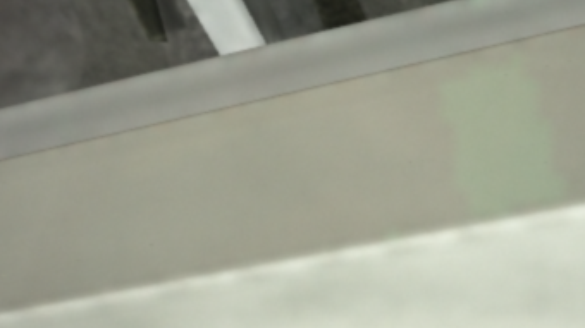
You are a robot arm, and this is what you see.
Where along the depth axis is pixel (475, 72), counting from the camera (millimetres)? Reply in plain English. Answer: Somewhere near 94 mm.
Where along the depth axis is pixel (375, 303), counting from the camera (millimetres)? Reply in plain English. Answer: Somewhere near 90 mm.
Where along the depth axis is pixel (124, 270), counting from the camera (millimetres)? Reply in plain English. Answer: Somewhere near 94 mm.
Where along the depth axis is pixel (357, 249), counting from the camera (millimetres)? Reply in plain English. Answer: Somewhere near 84 mm.
Where along the depth axis is pixel (11, 182), counting from the camera (millimetres)? Reply in plain English. Answer: Somewhere near 112 mm.
Where along the depth axis is pixel (301, 277), counting from the camera (millimetres)? Reply in plain English. Answer: Somewhere near 87 mm.
